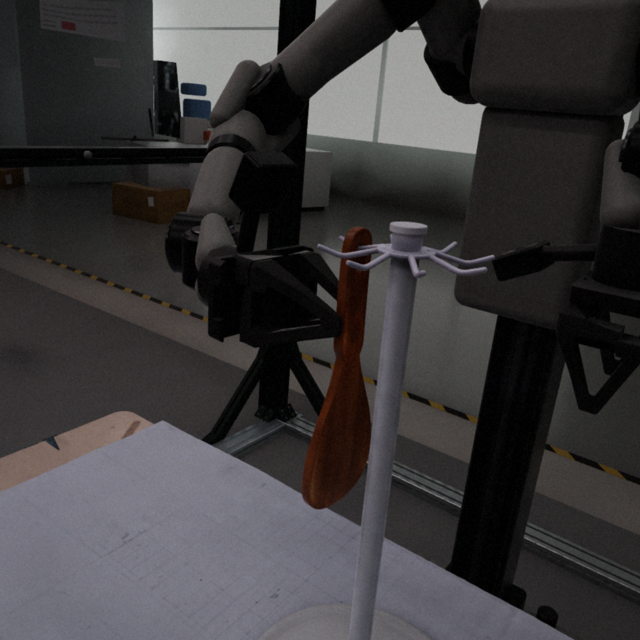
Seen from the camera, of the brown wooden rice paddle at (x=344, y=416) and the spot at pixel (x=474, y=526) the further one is the spot at pixel (x=474, y=526).
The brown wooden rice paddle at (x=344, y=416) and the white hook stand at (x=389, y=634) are twenty-eight centimetres apart.
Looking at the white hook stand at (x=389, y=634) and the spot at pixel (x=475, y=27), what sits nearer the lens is the white hook stand at (x=389, y=634).
